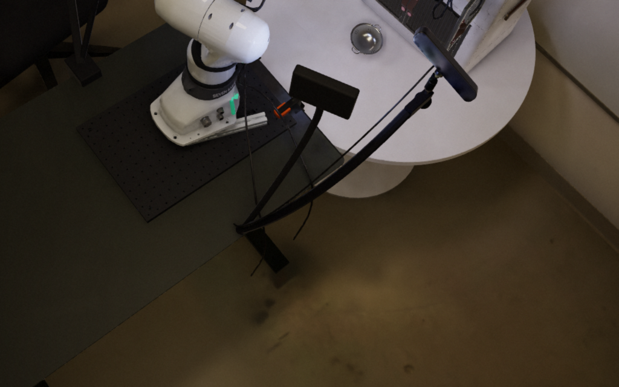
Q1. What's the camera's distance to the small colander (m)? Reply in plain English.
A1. The depth of the small colander is 2.21 m.

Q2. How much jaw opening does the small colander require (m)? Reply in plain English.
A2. The small colander has a width of 0.10 m.

